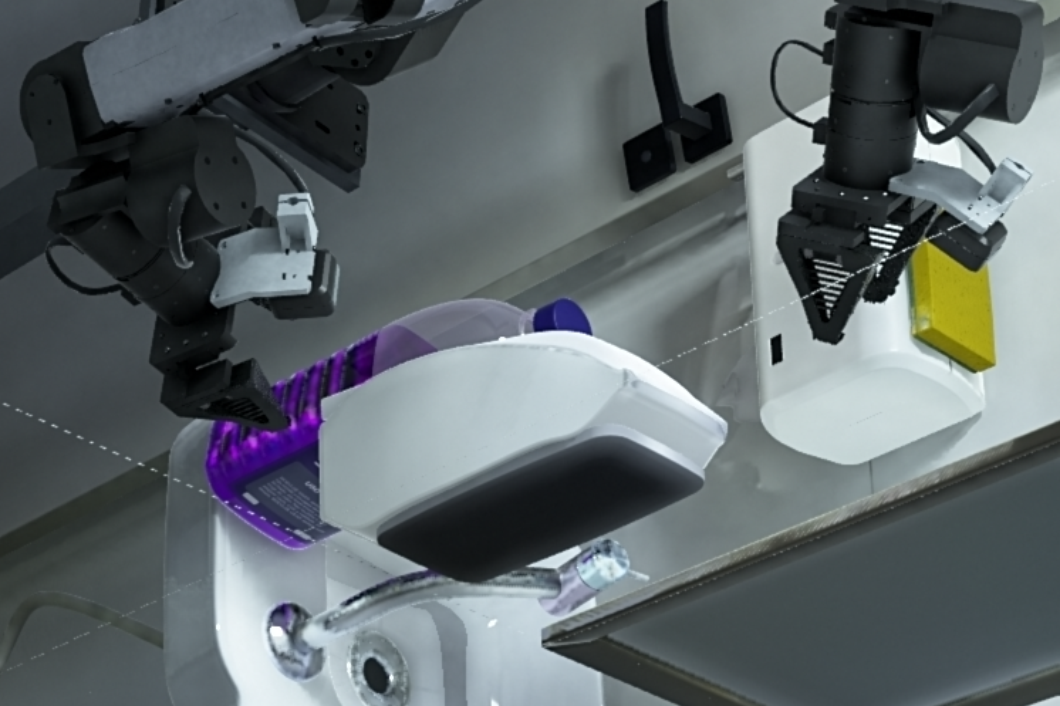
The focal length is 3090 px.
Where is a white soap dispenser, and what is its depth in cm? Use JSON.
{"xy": [664, 449], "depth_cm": 172.5}
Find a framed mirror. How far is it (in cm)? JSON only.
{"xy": [935, 558], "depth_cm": 184.8}
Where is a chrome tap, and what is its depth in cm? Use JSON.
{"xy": [563, 584], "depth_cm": 212.8}
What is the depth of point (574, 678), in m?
2.433
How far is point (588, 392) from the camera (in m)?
1.713
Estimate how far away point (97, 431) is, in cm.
289.0
